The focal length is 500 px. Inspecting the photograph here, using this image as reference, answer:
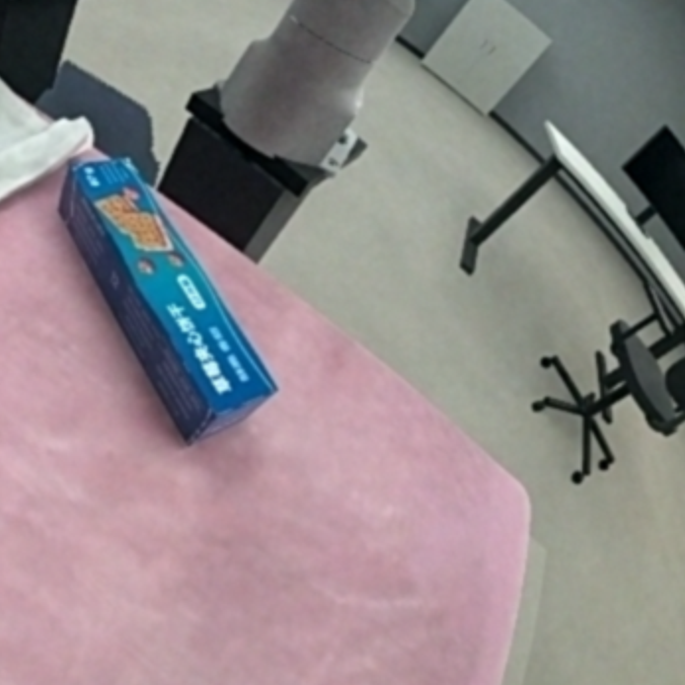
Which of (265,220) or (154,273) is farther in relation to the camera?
(265,220)

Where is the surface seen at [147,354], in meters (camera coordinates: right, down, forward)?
(-0.122, 0.007, 0.296)

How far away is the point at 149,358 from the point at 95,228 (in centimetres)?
9.8

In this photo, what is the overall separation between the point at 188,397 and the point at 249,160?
0.335 m

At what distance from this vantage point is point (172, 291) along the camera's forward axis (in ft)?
0.966

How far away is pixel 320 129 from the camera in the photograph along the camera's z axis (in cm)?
50.4

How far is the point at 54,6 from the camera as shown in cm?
55.5

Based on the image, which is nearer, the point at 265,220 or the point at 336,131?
the point at 336,131

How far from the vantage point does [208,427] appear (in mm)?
276

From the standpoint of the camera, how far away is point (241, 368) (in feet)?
0.966

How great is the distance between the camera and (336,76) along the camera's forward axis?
45.7cm

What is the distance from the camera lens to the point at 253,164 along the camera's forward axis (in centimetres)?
51.8

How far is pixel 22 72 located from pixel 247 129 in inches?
18.35

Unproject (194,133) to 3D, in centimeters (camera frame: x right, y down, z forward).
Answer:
(-15.8, -24.0, 51.5)

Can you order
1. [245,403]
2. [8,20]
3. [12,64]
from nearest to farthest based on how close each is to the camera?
[245,403] < [8,20] < [12,64]

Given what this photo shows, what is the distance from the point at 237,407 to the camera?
277mm

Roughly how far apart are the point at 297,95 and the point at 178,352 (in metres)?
0.329
